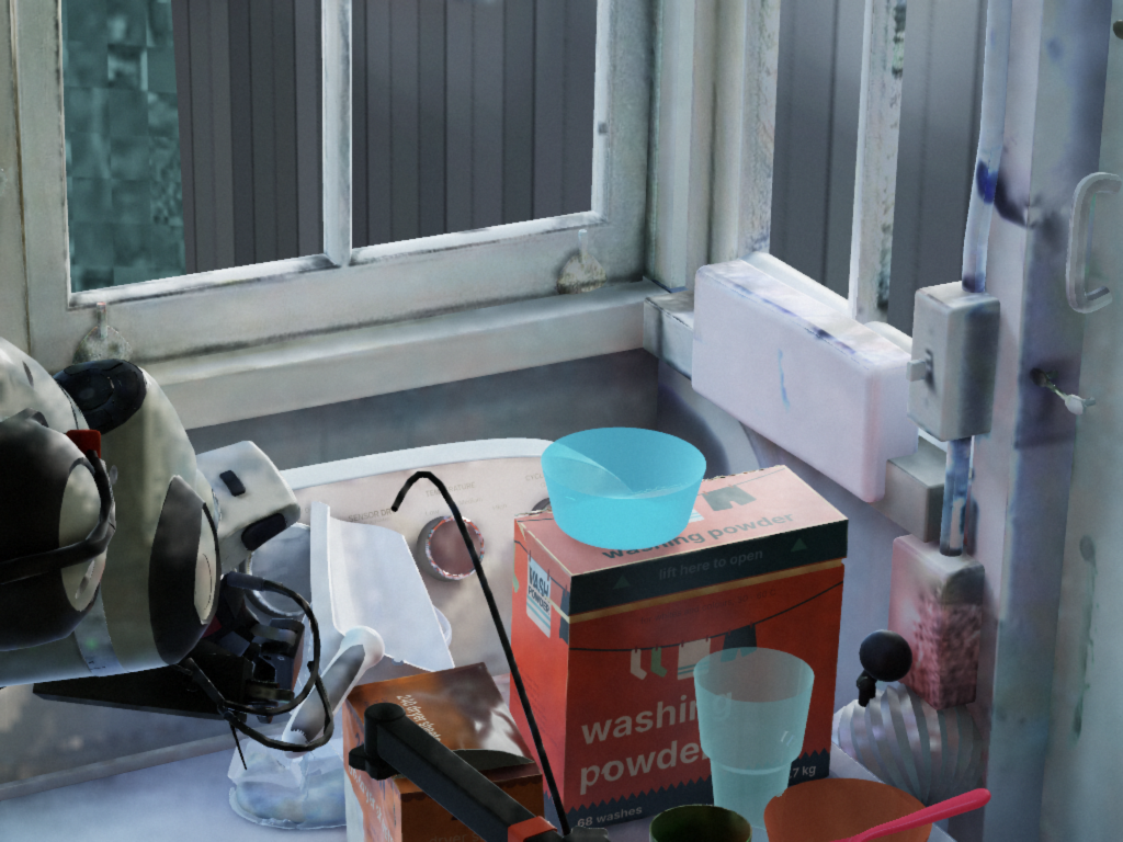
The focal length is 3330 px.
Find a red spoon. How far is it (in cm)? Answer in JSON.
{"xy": [953, 807], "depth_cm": 234.9}
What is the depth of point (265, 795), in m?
2.447
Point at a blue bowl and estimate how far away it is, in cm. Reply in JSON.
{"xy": [617, 475], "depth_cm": 245.4}
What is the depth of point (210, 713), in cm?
201.0
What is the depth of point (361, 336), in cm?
287.5
